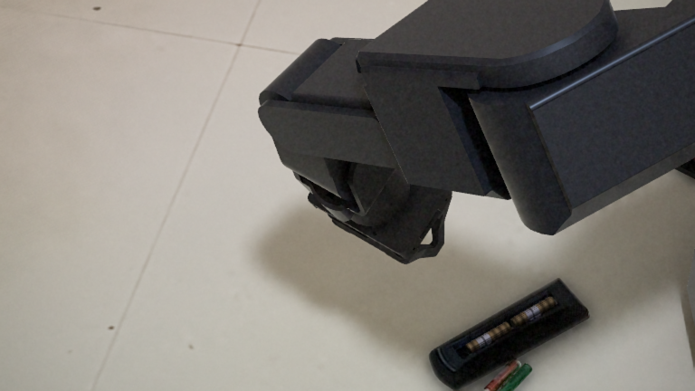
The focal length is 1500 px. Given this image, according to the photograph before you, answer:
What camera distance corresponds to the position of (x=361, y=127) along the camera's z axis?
3.096 ft

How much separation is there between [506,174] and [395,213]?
314 mm

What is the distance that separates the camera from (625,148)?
79.8cm

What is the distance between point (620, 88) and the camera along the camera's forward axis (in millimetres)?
786

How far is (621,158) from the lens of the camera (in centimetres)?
79.9

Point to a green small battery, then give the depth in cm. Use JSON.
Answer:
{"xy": [518, 376], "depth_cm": 143.6}

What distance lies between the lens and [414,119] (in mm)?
880

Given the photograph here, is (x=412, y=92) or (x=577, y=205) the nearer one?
(x=577, y=205)

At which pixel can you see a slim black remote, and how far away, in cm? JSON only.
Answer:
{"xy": [500, 346], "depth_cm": 144.7}

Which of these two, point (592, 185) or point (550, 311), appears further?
point (550, 311)

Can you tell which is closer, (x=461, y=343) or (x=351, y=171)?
(x=351, y=171)

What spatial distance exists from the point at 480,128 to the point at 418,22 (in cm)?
8.0

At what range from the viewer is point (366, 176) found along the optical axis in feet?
3.51

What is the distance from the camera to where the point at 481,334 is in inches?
57.94

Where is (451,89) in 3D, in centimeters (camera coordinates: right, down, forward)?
(5.9, -6.0, 84.8)

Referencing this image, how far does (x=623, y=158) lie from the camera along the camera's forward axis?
0.80 m

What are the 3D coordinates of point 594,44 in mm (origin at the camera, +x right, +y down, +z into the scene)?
(129, -79, 785)

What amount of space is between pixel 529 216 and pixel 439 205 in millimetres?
303

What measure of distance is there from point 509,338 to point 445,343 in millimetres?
61
